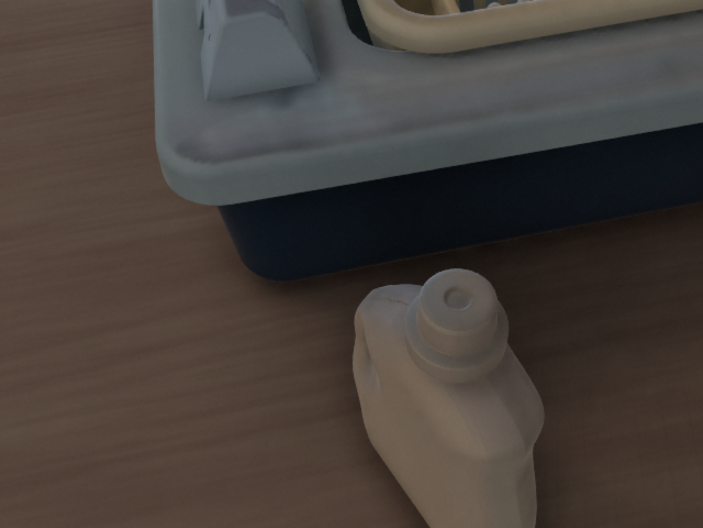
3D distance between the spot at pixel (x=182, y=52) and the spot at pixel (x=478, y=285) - 11.0 cm
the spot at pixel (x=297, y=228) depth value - 22.7 cm
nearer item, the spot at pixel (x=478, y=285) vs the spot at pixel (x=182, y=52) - The spot at pixel (x=478, y=285)
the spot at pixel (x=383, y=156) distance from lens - 18.0 cm
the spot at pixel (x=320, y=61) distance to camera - 19.4 cm
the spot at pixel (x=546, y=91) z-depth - 18.1 cm
